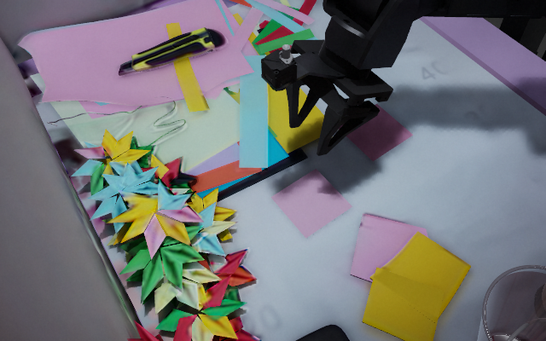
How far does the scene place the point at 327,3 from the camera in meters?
0.498

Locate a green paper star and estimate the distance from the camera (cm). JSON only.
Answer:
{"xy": [154, 268], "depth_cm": 54.5}

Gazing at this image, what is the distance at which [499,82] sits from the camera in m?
0.730

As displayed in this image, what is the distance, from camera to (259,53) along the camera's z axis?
2.560 ft

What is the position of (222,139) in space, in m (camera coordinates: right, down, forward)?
(-0.069, -0.042, 0.685)

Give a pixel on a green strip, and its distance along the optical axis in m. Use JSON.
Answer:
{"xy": [271, 25], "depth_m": 0.820}

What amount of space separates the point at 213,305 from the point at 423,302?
0.225 m

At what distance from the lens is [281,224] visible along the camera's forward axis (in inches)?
24.19

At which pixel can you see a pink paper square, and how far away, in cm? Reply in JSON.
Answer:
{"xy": [304, 205], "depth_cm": 62.5}

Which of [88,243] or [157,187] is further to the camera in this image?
[157,187]

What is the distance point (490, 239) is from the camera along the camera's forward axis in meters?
0.589

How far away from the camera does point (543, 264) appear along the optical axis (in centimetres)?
56.8

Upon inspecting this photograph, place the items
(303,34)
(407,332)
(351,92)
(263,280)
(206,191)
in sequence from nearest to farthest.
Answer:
1. (351,92)
2. (407,332)
3. (263,280)
4. (206,191)
5. (303,34)

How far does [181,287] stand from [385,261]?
22.9cm

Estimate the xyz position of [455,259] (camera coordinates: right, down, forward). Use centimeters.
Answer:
(20.5, 10.0, 57.2)

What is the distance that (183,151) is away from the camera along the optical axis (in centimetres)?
67.7

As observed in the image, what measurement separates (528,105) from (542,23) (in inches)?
10.58

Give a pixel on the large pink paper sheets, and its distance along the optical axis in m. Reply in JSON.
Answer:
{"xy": [78, 49], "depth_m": 0.795}

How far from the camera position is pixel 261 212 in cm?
62.6

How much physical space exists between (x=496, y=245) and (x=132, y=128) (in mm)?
490

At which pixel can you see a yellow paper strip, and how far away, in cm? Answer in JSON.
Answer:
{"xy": [198, 99], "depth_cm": 72.0}

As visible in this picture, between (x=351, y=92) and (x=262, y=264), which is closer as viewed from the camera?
(x=351, y=92)
